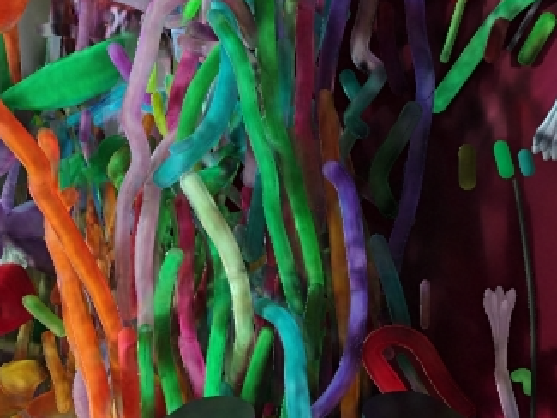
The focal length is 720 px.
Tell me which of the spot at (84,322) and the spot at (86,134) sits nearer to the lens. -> The spot at (84,322), I think.
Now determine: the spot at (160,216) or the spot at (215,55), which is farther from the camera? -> My answer is the spot at (160,216).
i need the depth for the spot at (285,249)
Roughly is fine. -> I'd say 22 cm.
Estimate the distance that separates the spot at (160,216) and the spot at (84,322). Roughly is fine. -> Just about 6 cm.
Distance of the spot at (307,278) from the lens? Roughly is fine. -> Around 25 cm.
